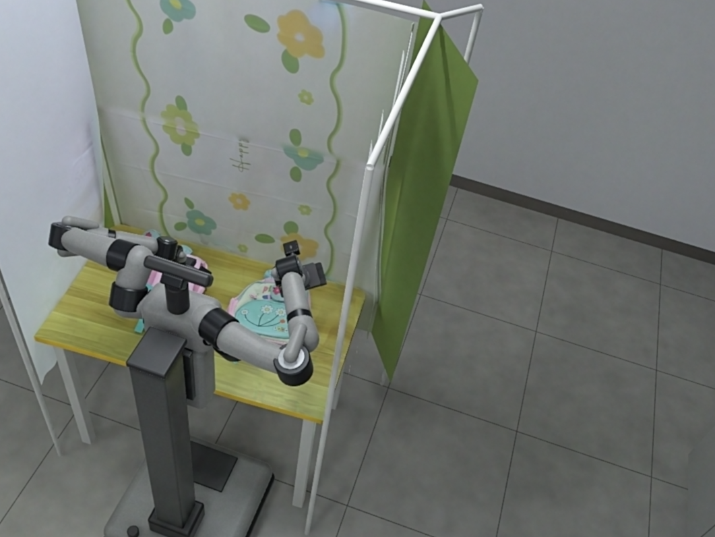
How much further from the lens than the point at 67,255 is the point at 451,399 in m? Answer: The point at 451,399 sits 1.30 m further back.
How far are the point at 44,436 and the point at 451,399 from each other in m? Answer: Straight line: 1.74 m.
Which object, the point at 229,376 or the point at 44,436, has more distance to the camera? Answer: That would be the point at 44,436.
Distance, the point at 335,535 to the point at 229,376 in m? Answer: Roughly 0.88 m in a straight line.
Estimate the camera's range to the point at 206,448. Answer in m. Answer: I'd estimate 2.83 m.
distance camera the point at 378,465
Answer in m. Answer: 3.11 m or so.
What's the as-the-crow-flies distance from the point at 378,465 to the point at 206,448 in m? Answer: Roughly 0.73 m.
